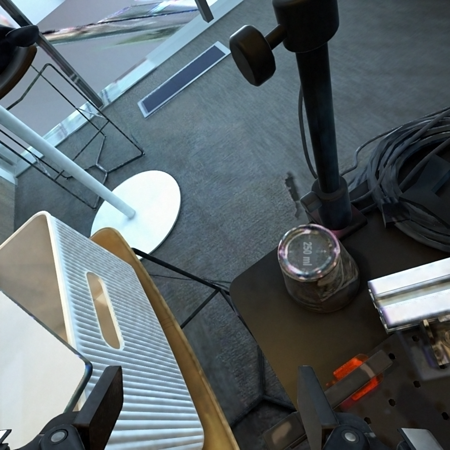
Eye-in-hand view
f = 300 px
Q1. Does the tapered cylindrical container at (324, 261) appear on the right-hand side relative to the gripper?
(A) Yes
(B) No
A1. (A) Yes

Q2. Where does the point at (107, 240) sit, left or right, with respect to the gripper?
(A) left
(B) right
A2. (A) left

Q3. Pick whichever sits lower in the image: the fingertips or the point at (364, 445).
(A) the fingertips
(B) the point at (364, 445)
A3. (B) the point at (364, 445)

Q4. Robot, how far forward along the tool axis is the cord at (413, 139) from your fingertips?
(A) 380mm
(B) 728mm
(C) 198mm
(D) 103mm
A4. (C) 198mm

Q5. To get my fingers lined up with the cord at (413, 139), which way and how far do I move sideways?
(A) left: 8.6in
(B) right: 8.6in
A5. (B) right: 8.6in

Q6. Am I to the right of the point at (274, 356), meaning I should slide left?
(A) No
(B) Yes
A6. (A) No

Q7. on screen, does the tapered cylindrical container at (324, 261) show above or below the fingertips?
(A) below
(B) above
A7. (B) above

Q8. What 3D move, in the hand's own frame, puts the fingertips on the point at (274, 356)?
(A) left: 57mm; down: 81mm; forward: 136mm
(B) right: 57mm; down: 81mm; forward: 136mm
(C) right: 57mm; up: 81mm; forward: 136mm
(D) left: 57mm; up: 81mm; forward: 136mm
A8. (B) right: 57mm; down: 81mm; forward: 136mm

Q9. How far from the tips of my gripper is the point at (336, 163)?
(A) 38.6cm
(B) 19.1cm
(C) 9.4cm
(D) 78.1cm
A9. (B) 19.1cm

